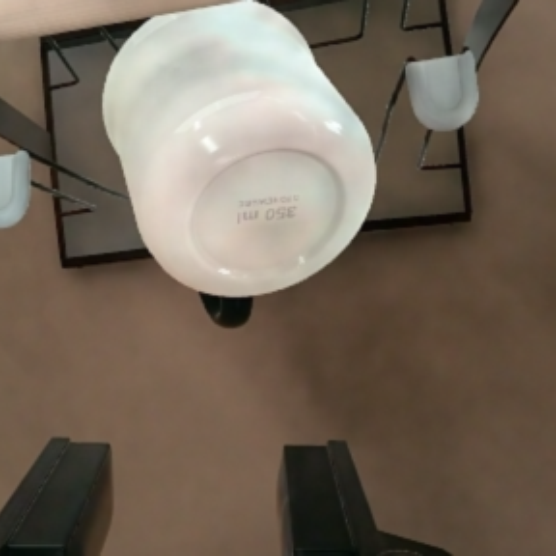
### Relative to the gripper, how far over to the left or right is the white cup at (219, 153)? In inches, please.
right 0.1

### Lining up with the point at (497, 190) — what's the left/right and up/down move for the gripper? In inches, please.
right 5.7 / up 2.3

### Is the robot's tool lined up with the point at (340, 367), allowing 1 in of error?
nope

### For the point at (2, 309), what's the left/right correction for the gripper? In inches, please.
left 5.2

### What's the tool-frame vertical offset between the gripper's line and the white cup at (219, 153)? In inches, please.
up 3.1

